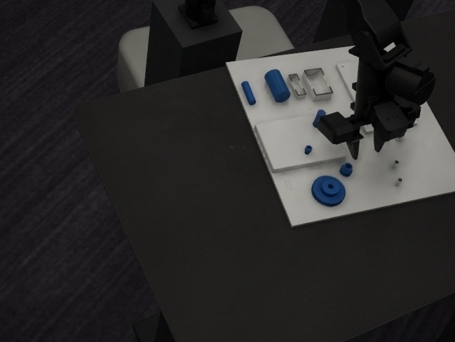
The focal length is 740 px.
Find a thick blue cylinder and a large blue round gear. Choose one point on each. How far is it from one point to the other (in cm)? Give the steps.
Thick blue cylinder: at (275, 86), depth ≈ 142.3 cm
Large blue round gear: at (335, 192), depth ≈ 132.6 cm
Difference in the image plane ≈ 23.0 cm
Depth difference = 142.3 - 132.6 = 9.7 cm
Total distance = √(difference in the image plane² + depth difference²) = √(23.0² + 9.7²) = 25.0 cm
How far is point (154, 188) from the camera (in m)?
1.289
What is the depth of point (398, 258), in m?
1.308
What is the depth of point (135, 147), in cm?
132.7
